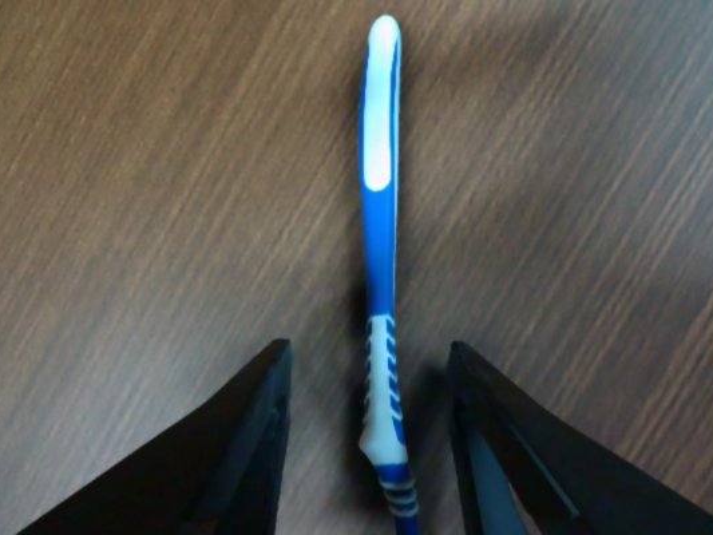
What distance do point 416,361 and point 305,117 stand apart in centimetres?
7.6

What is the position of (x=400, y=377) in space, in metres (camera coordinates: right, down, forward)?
(0.012, 0.031, 0.111)

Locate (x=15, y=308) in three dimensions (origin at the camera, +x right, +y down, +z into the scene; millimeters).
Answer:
(-107, 13, 127)

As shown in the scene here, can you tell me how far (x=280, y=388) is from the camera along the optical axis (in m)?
0.089

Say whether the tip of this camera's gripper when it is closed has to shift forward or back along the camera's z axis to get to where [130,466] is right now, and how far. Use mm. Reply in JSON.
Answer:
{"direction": "back", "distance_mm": 54}

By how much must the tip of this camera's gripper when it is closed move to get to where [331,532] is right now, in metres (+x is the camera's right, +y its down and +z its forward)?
(-0.011, 0.051, 0.008)

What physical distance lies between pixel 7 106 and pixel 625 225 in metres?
0.187

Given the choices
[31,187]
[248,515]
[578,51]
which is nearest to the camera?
[248,515]

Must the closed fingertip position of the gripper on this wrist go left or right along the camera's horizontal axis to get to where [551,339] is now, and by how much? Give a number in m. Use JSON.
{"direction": "right", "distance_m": 0.048}

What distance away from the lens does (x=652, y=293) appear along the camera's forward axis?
10.3 centimetres

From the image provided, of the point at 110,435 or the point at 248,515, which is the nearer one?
the point at 248,515

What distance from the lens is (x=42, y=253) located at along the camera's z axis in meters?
0.126

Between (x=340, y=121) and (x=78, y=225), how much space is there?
0.087 metres

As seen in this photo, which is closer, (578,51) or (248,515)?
(248,515)

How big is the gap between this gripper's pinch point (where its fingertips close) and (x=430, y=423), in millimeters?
25

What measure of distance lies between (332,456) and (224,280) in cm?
5.9

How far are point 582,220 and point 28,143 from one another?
0.545 ft

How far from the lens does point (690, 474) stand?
0.101m

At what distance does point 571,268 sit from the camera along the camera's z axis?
0.346 feet

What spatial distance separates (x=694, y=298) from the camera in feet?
0.333

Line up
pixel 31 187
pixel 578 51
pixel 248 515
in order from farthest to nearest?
pixel 31 187, pixel 578 51, pixel 248 515

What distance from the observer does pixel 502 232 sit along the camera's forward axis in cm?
10.8

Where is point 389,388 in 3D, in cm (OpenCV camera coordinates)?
(0.8, 3.0, 9.9)

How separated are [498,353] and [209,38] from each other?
0.123 meters

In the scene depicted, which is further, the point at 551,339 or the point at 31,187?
the point at 31,187

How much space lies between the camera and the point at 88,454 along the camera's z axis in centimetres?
12.3

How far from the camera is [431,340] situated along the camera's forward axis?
0.110 metres
